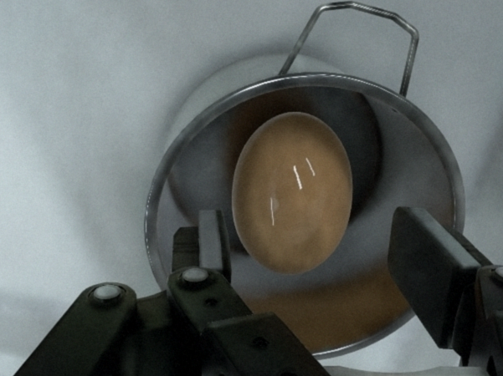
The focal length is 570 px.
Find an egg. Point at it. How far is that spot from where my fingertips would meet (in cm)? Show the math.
Where the fingertips would meet: pixel (304, 236), depth ≈ 16.7 cm
Egg: pixel (269, 185), depth ≈ 19.4 cm
Forward = object depth - fingertip depth = 19.4 - 16.7 = 2.7 cm
Right of the fingertips ≈ -0.6 cm
Down from the fingertips ≈ -1.5 cm
Distance = sqrt(forward^2 + right^2 + down^2) = sqrt(2.7^2 + (-0.6)^2 + (-1.5)^2) = 3.1 cm
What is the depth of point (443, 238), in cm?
13.7
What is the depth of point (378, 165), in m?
0.232
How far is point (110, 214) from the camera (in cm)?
24.6
